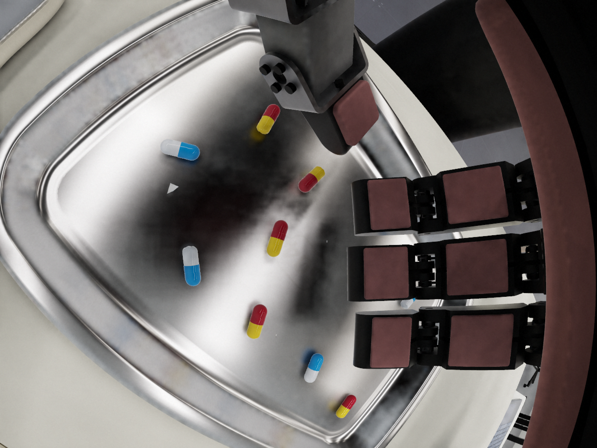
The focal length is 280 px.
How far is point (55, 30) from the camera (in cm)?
8.6
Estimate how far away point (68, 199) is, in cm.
9.9
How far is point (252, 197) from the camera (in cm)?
14.2
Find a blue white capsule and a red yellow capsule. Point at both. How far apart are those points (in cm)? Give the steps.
Blue white capsule: pixel (312, 370), depth: about 14.9 cm
Red yellow capsule: pixel (307, 183), depth: about 14.7 cm
Difference across the image: about 10.8 cm
Depth difference = 14.9 - 14.7 = 0.2 cm
Straight-line distance = sqrt(difference across the image^2 + depth difference^2) = sqrt(10.8^2 + 0.2^2) = 10.8 cm
